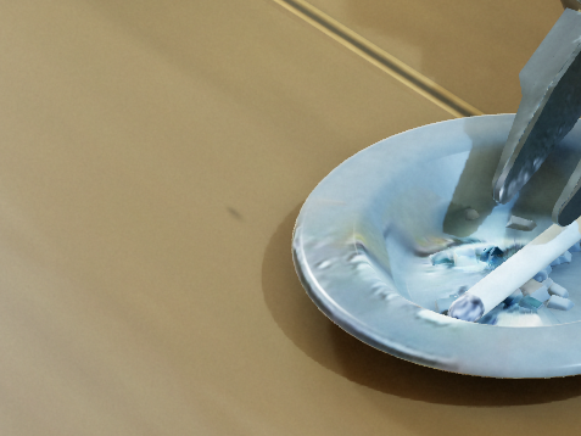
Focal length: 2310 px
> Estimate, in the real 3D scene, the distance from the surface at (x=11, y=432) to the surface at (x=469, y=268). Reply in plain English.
Measured point to point, the surface at (x=11, y=432) and the surface at (x=469, y=268) are 5.4 in apart.
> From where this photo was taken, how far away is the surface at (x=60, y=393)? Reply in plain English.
The surface at (x=60, y=393) sits 24.3 in from the camera.
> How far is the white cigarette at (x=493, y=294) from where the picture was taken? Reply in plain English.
Looking through the camera, the white cigarette at (x=493, y=294) is about 24.7 in away.
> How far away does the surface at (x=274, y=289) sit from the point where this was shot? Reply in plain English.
The surface at (x=274, y=289) has a depth from the camera of 25.7 in.
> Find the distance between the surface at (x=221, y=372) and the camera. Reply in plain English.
The image puts the surface at (x=221, y=372) at a depth of 24.5 in.
